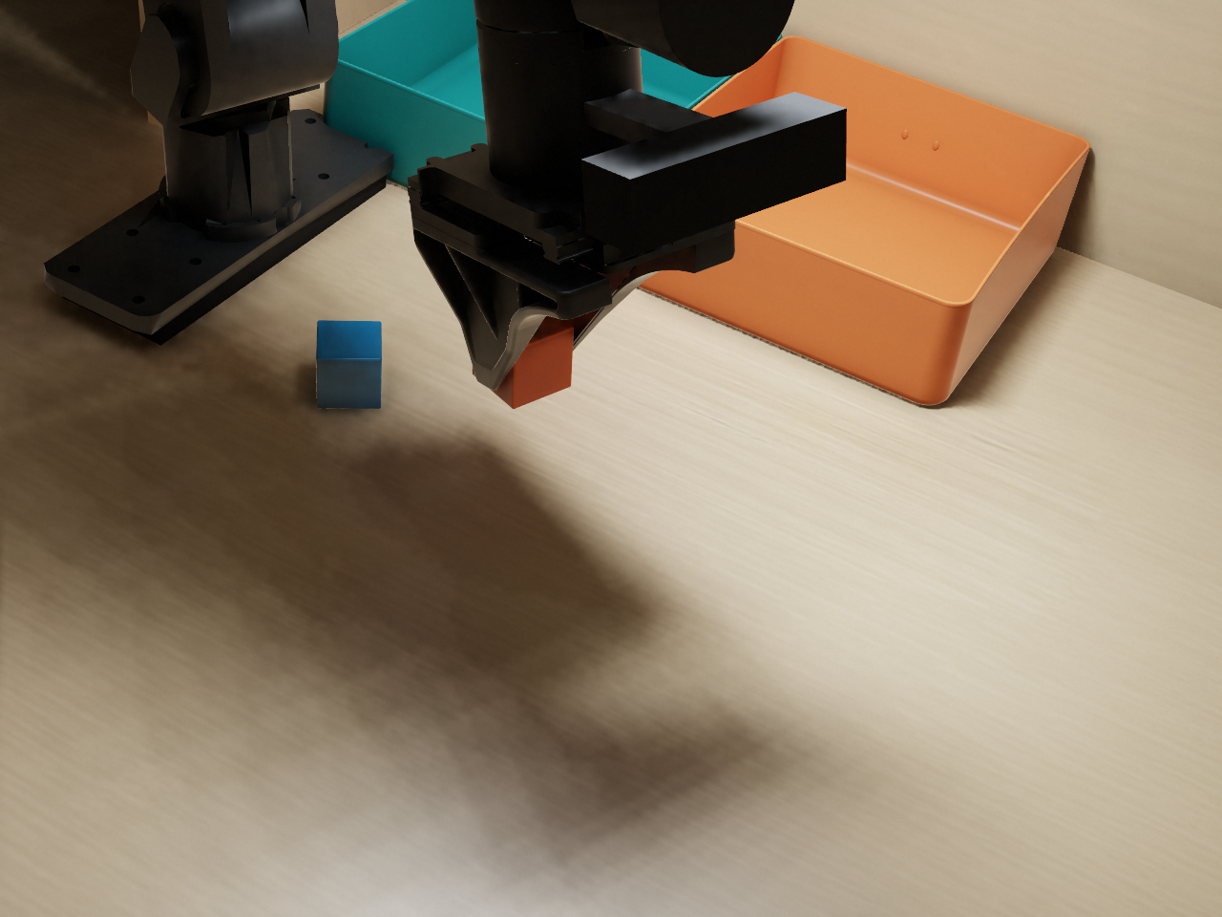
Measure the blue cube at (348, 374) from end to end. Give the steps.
Actual size ~ 4.1 cm
Edge pixels: (348, 321), (348, 408)
Apparent size = 408 - 321 = 87 px
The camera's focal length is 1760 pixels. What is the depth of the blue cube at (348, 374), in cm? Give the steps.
Depth = focal length * actual size / apparent size = 1760 * 4.1 / 87 = 82.9 cm
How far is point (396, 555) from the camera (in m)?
0.747
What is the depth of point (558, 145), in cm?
60.8
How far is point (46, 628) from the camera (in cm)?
69.7
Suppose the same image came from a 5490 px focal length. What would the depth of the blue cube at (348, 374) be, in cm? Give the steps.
Depth = focal length * actual size / apparent size = 5490 * 4.1 / 87 = 258.7 cm
